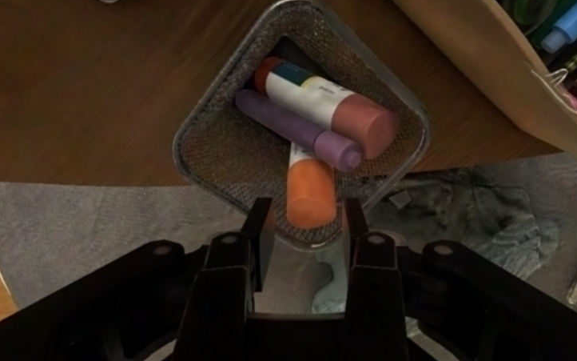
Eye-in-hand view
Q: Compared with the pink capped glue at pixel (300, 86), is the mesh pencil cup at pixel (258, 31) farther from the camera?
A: no
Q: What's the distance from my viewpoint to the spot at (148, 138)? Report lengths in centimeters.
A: 26.8 cm
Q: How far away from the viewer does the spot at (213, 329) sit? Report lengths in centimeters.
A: 6.5 cm
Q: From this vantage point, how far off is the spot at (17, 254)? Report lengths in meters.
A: 0.827 m
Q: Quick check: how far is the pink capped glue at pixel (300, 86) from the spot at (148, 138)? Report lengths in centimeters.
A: 13.0 cm
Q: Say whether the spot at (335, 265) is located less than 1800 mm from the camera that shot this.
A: yes
